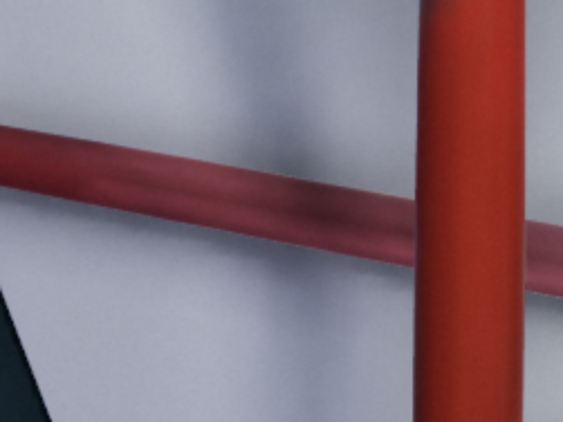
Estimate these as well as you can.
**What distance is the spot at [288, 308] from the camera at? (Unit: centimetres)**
15.7 cm

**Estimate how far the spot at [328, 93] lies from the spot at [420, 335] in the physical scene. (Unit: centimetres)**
5.4 cm

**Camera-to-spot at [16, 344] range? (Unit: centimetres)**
16.4 cm

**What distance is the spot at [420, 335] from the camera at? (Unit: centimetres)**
10.8 cm

